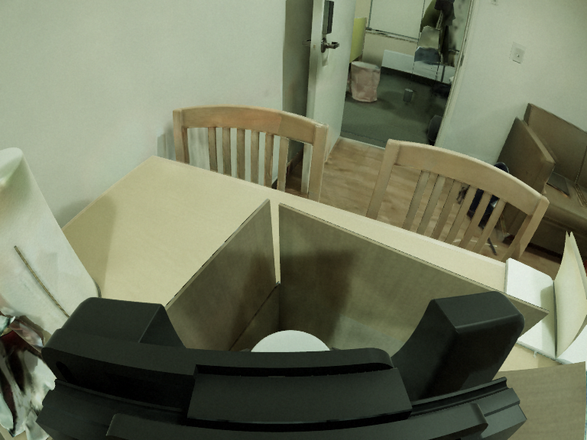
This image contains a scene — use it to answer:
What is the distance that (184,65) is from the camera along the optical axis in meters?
0.821

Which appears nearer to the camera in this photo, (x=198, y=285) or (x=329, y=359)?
(x=329, y=359)

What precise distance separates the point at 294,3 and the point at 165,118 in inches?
40.99

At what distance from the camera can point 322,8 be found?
114.0cm

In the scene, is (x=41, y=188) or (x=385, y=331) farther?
(x=41, y=188)

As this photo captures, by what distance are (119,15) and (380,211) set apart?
1698mm

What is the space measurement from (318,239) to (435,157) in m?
0.608

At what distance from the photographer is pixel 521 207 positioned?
1.968 ft

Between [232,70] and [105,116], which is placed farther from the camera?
[232,70]

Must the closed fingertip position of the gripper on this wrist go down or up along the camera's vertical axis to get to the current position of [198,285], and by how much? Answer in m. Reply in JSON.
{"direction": "up", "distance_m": 0.040}

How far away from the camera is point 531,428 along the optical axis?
11.8cm

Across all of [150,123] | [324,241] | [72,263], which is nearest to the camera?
[324,241]

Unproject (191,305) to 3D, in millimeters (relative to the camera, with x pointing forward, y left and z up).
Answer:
(146, 55, -46)

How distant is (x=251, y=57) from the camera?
114.7 cm

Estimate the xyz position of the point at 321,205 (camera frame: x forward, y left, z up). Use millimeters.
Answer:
(637, -61, 31)

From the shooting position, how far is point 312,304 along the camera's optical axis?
9.91 inches

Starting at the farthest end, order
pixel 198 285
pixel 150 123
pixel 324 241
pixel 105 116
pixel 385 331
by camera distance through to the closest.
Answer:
pixel 150 123 → pixel 105 116 → pixel 385 331 → pixel 324 241 → pixel 198 285

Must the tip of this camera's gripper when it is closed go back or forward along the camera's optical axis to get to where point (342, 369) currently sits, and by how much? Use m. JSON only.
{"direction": "back", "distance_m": 0.113}

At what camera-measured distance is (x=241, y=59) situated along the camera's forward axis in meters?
1.092

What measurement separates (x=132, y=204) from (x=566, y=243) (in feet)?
3.142

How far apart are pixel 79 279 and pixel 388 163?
0.702m

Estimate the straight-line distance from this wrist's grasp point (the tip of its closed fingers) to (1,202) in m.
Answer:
0.335

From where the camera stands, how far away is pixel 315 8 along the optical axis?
1139 mm

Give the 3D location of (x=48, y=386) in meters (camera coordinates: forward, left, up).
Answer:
(0.290, 0.384, -0.262)

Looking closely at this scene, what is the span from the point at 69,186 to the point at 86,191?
0.201 ft

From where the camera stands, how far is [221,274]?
16.6cm

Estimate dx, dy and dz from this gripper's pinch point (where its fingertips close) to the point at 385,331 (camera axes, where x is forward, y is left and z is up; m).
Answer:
(0.071, -0.079, -0.017)
